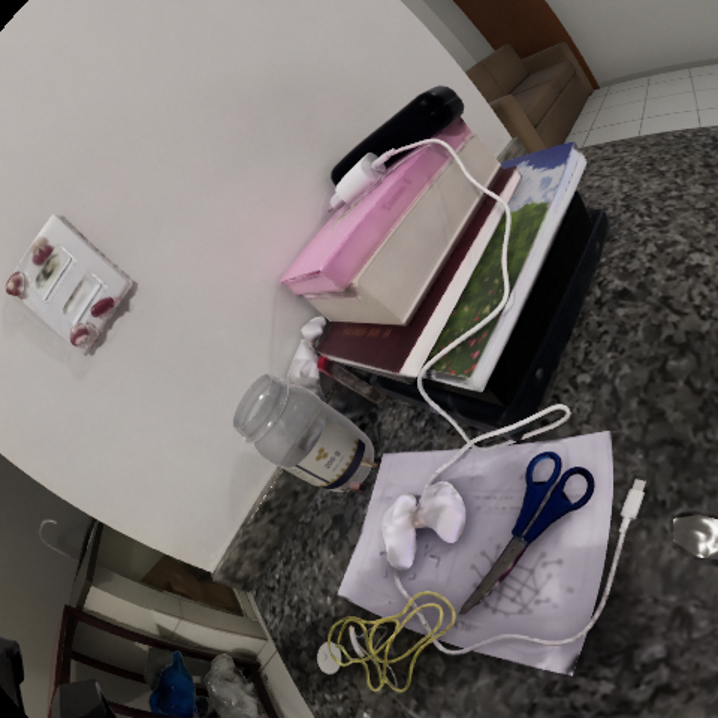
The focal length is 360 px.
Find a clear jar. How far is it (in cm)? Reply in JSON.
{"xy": [284, 418], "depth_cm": 29.0}
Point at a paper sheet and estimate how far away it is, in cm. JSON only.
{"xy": [495, 488], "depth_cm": 24.8}
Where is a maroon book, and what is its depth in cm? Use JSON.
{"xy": [382, 349], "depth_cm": 28.1}
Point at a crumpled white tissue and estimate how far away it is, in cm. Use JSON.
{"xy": [301, 373], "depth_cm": 36.4}
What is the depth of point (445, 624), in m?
0.199
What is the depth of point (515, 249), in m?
0.261
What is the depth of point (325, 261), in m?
0.240
